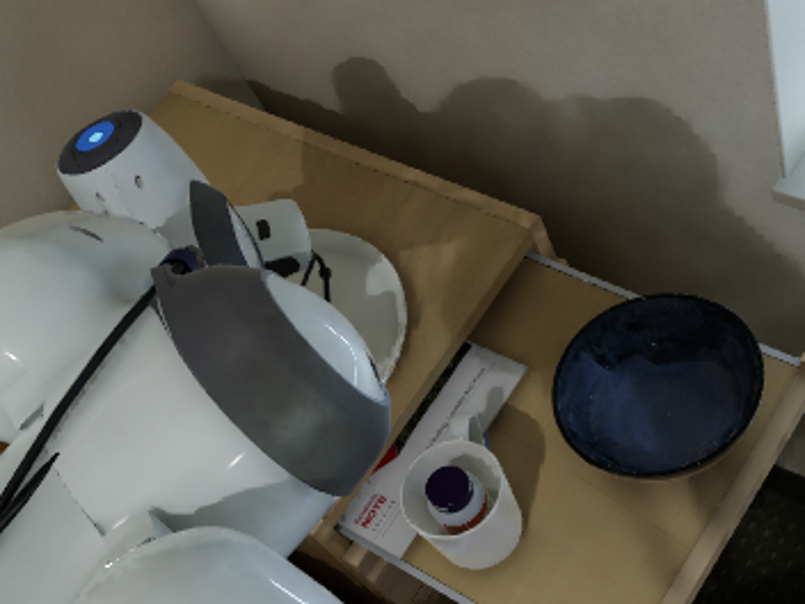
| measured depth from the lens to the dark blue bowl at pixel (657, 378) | 1092 mm |
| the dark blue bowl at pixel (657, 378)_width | 186 mm |
